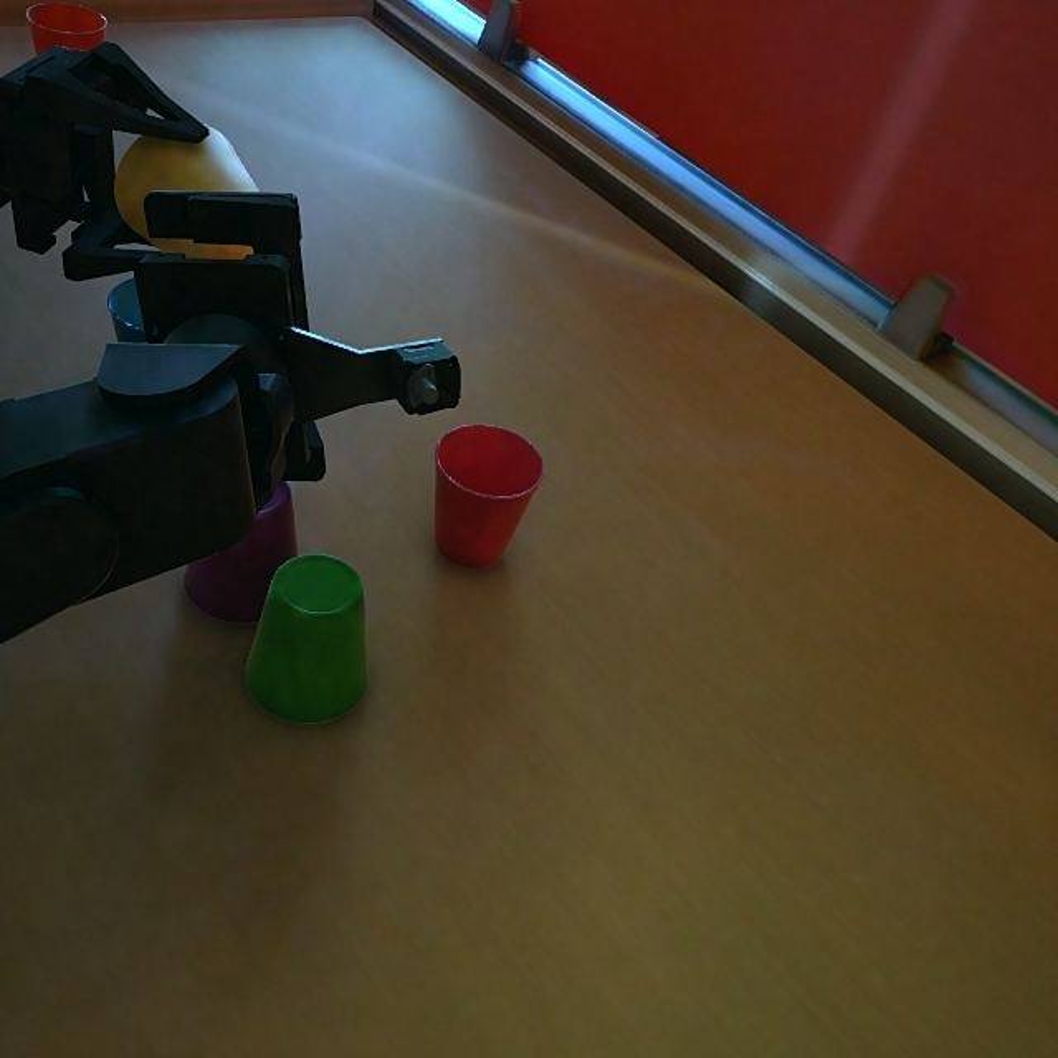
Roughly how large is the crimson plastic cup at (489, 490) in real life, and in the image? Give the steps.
Physical span ≈ 10.0 cm
Opposite edges: (489, 425), (489, 564)
Span in the image = 564 - 425 = 139 px
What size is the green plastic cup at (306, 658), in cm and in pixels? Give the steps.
Physical span ≈ 10.3 cm
Opposite edges: (306, 554), (306, 723)
Span in the image = 723 - 554 = 169 px
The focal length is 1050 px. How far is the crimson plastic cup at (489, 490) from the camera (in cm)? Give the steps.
Distance = focal length · physical span / span in the image = 1050 · 10.0 / 139 = 75.5 cm
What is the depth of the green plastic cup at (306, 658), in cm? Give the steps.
Distance = focal length · physical span / span in the image = 1050 · 10.3 / 169 = 64.0 cm
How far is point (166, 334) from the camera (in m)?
0.46
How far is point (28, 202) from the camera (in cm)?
60.7
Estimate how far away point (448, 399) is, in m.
0.47
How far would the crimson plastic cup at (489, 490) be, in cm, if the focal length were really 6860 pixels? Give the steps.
Distance = focal length · physical span / span in the image = 6860 · 10.0 / 139 = 493.5 cm
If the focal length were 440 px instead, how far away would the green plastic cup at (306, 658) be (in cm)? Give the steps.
Distance = focal length · physical span / span in the image = 440 · 10.3 / 169 = 26.8 cm
